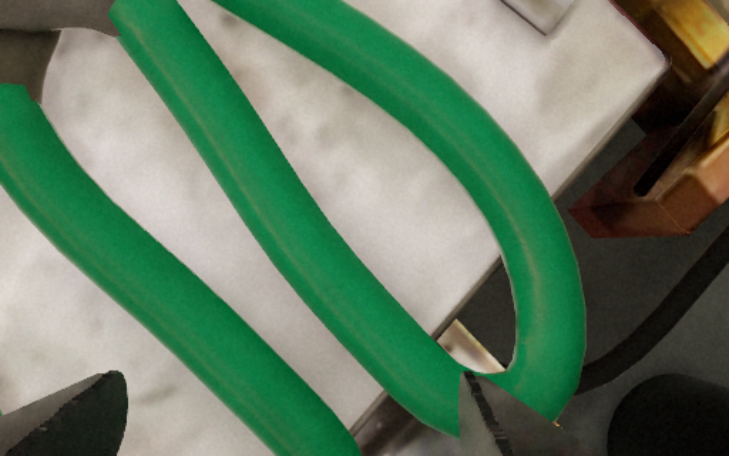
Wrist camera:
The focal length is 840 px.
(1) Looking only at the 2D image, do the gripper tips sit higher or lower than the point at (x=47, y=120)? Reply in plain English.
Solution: In the 2D image, the gripper tips appear lower than the point at (x=47, y=120).
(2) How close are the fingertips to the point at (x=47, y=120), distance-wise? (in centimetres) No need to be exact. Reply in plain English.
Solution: The straight-line distance between the gripper tips and the point at (x=47, y=120) is 7 cm.
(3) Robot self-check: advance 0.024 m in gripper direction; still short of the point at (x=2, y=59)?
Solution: yes
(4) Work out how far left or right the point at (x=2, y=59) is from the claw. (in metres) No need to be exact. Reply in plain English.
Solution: Relative to the jaws, the side-to-side position of the point at (x=2, y=59) is 0.05 m left.
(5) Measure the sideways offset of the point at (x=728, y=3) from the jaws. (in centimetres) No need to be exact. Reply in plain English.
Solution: The side offset from the fingertips to the point at (x=728, y=3) works out to 19 cm right.
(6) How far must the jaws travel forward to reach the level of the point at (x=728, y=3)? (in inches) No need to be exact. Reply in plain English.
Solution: In the gripper's forward direction, the gap from the tips to the point at (x=728, y=3) measures 14 in.
